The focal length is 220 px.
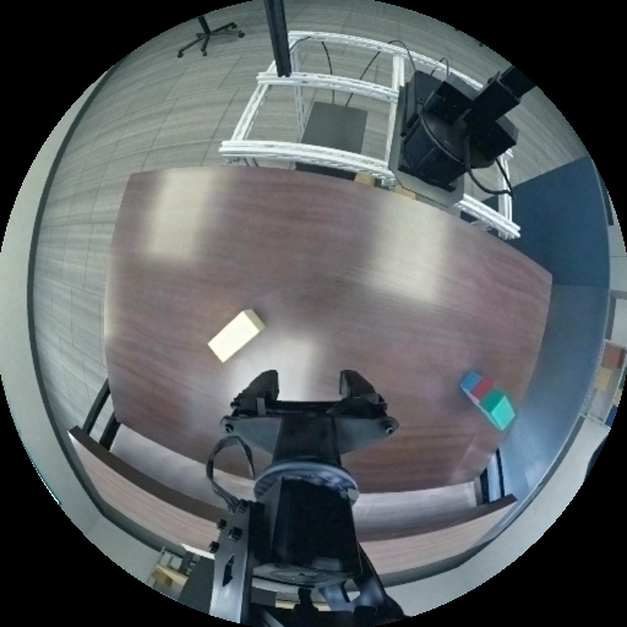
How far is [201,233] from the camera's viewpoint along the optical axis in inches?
9.51

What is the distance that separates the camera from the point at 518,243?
491 millimetres

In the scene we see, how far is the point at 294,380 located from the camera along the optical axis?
0.865 feet

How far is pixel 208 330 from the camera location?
257mm

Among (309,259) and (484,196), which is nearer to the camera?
(309,259)

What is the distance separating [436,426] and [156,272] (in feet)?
1.552

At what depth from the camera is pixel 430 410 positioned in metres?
0.270

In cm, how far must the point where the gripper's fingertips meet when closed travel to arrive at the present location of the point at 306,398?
10.9

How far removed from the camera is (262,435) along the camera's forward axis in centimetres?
10.8

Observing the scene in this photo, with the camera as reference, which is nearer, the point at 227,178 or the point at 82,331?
the point at 227,178

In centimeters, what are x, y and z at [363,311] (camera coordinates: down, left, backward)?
(-0.2, -5.8, -25.3)

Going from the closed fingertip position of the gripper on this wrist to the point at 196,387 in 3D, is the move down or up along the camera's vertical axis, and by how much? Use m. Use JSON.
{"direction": "down", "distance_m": 0.049}

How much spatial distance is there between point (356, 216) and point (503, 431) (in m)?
0.491

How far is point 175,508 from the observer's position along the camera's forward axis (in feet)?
0.513

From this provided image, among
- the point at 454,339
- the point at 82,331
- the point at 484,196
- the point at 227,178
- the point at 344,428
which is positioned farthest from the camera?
the point at 82,331

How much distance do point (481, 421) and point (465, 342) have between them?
0.174m

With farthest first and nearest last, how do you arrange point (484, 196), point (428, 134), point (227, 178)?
point (484, 196), point (227, 178), point (428, 134)

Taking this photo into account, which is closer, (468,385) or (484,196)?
(468,385)

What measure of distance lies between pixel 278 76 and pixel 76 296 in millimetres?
1941

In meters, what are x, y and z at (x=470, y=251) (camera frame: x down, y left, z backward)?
(-0.085, -0.217, -0.241)

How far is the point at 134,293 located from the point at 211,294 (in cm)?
14.2

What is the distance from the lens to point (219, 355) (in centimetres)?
23.1

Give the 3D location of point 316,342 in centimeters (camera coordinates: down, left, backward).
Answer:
(3.4, -0.4, -25.7)

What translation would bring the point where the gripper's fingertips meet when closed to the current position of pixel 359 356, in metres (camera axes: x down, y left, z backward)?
(-0.003, -0.059, -0.087)

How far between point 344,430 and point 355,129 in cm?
66.0

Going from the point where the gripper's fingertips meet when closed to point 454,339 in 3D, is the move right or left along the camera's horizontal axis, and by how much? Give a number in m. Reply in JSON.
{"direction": "right", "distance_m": 0.197}

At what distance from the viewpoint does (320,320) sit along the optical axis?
254 mm
